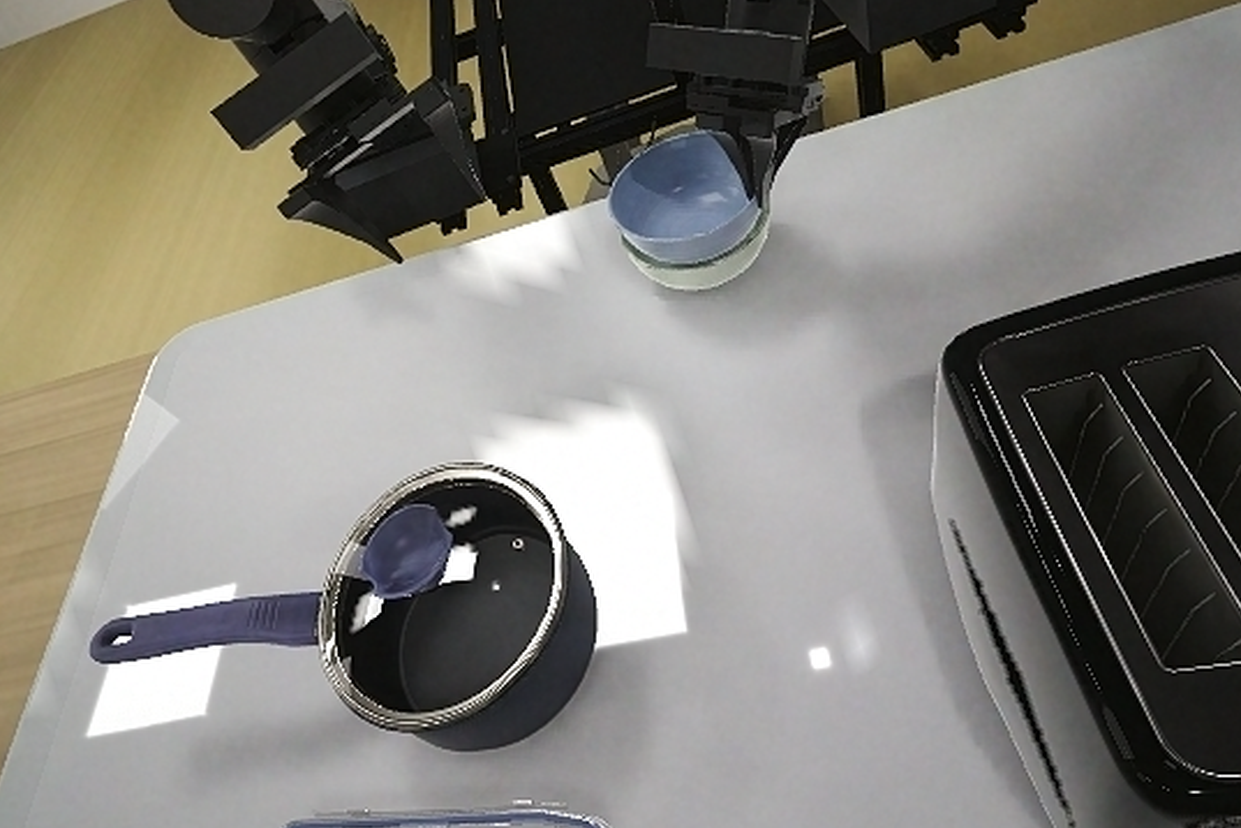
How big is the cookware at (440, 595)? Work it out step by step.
Actual span ≈ 16.3 cm
Opposite edges: (341, 695), (541, 495)
Span in pixels = √((541 - 341)² + (695 - 495)²) = 283 px
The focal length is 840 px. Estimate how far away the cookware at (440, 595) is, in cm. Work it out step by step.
Distance = focal length · actual span / span in pixels = 840 · 16.3 / 283 = 48.4 cm
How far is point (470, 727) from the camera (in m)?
0.488
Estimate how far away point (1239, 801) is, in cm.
28.6
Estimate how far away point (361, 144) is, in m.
0.555
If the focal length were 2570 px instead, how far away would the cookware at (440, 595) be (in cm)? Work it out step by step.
Distance = focal length · actual span / span in pixels = 2570 · 16.3 / 283 = 148.0 cm
